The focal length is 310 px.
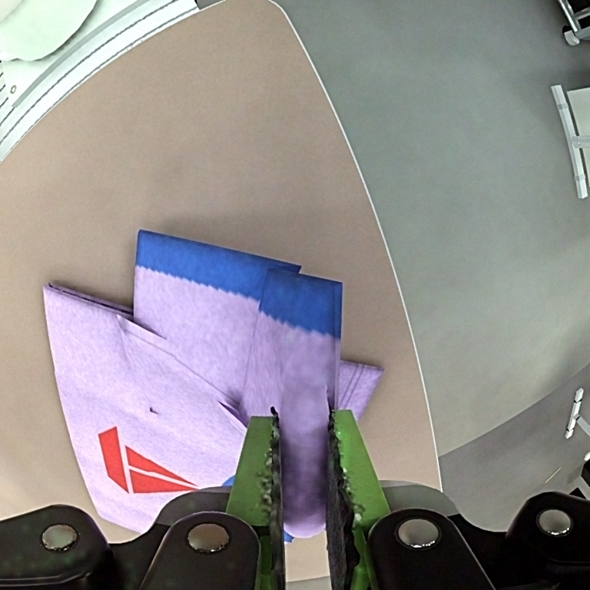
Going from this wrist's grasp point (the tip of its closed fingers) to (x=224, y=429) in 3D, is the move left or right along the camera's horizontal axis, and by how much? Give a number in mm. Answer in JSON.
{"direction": "left", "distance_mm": 41}

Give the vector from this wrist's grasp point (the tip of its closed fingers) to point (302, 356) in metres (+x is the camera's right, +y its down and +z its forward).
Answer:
(0.000, -0.023, 0.004)

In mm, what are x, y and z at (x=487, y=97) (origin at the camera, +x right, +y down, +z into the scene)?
(735, -753, 832)

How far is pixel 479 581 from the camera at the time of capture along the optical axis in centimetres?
1.7

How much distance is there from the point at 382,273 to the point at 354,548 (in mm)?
147

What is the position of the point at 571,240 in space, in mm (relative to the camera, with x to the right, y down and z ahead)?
(1333, -261, 1032)

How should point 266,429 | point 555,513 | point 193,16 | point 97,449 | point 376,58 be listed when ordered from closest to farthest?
point 555,513 < point 266,429 < point 193,16 < point 97,449 < point 376,58

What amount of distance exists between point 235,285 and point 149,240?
0.169 feet

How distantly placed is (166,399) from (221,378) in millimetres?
63

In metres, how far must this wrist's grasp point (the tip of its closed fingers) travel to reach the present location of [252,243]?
0.11

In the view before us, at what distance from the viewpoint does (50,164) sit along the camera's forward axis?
0.429 feet

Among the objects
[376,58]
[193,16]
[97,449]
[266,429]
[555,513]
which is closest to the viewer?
[555,513]

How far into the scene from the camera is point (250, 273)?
0.11 metres

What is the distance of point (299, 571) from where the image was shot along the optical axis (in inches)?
12.17

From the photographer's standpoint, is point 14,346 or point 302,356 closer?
point 302,356

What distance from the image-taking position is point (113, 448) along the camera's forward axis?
0.638ft

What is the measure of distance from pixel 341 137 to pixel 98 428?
0.26 meters

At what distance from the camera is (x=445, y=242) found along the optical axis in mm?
1030

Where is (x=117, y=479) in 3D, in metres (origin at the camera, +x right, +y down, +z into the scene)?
(-0.163, 0.170, 0.211)

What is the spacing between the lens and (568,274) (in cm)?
109.1

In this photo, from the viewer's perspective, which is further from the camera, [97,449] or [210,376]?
[97,449]

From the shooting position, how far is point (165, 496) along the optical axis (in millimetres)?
217

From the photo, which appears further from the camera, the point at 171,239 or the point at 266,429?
the point at 171,239

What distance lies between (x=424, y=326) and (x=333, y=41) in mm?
1115

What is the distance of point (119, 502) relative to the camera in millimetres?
225

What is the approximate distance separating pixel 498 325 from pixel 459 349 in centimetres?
22.3

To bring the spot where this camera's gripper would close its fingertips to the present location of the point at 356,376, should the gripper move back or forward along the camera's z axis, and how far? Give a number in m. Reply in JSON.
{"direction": "forward", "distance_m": 0.108}
